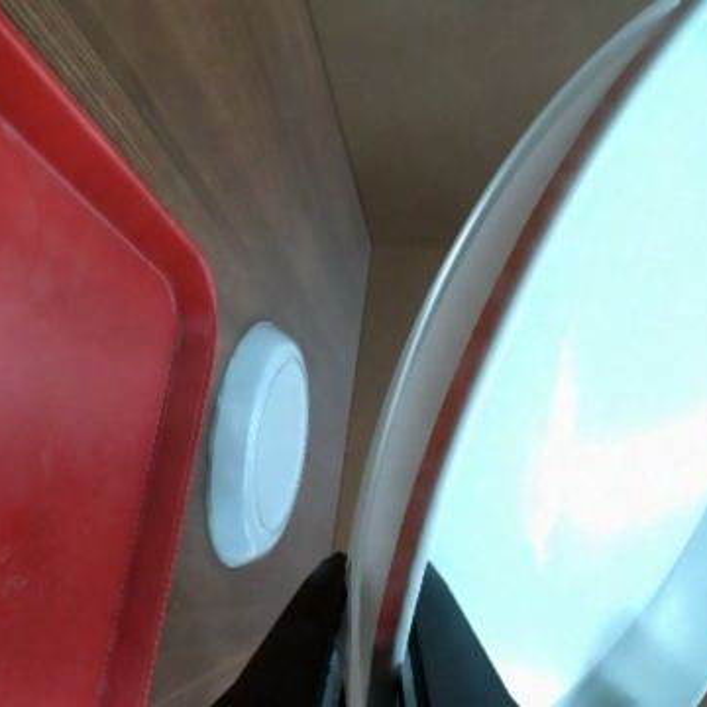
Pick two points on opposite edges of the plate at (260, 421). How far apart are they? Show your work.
True size ~ 17.2 cm
Edge pixels: (240, 565), (274, 324)
Size in the image = sqrt((274 - 240)**2 + (565 - 324)**2) = 243 px
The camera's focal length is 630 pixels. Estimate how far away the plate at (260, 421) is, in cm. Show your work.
Distance from the camera = focal length * true size / size in the image = 630 * 17.2 / 243 = 44.6 cm
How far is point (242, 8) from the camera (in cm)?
38.7
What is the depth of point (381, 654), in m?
0.065
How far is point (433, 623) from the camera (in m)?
0.071
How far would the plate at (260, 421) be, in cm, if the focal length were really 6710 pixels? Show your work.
Distance from the camera = focal length * true size / size in the image = 6710 * 17.2 / 243 = 474.9 cm
